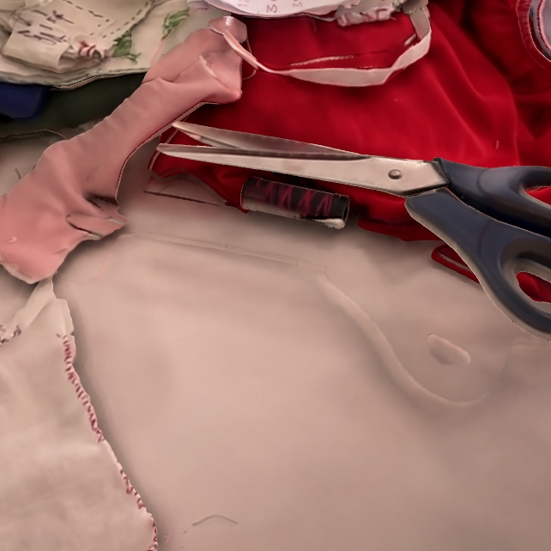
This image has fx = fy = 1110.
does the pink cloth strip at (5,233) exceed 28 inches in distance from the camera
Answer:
no
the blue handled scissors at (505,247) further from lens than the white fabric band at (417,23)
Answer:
no
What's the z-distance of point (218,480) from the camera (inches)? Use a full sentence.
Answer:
Point (218,480) appears at a camera distance of 18.7 inches.
